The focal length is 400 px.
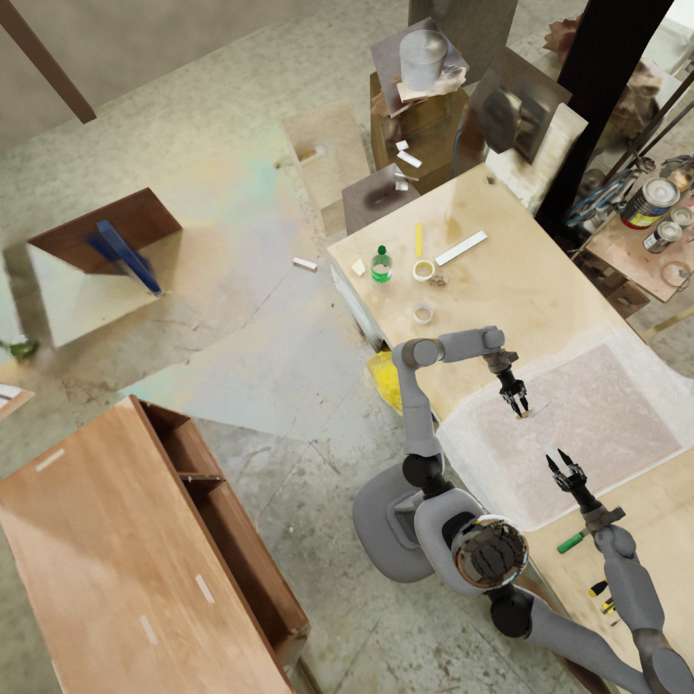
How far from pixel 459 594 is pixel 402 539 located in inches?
39.30

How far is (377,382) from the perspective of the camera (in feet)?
7.380

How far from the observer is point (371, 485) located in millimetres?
2211

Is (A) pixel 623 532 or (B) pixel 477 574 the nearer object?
(B) pixel 477 574

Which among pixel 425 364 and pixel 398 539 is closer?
pixel 425 364

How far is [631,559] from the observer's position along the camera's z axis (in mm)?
1180

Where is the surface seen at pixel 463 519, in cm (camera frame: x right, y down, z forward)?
(32.1, 47.4, 111.2)

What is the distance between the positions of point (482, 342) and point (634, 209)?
3.910ft

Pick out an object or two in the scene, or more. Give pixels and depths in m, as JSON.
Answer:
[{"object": "small paint can", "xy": [657, 238], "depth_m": 1.866}, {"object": "large paint can", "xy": [660, 188], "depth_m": 1.844}, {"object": "white strip", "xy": [461, 249], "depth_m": 1.878}]

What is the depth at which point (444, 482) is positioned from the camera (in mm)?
1212

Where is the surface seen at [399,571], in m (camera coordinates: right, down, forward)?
(0.268, 1.146, 2.064)

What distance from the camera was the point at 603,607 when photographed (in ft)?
4.633

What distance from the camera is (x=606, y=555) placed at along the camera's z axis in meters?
1.196

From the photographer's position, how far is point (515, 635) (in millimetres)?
1065

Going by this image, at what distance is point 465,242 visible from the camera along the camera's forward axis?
1887 mm

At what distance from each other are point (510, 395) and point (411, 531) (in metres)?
0.827

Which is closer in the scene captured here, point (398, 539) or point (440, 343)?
point (440, 343)

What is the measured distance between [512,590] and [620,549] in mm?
370
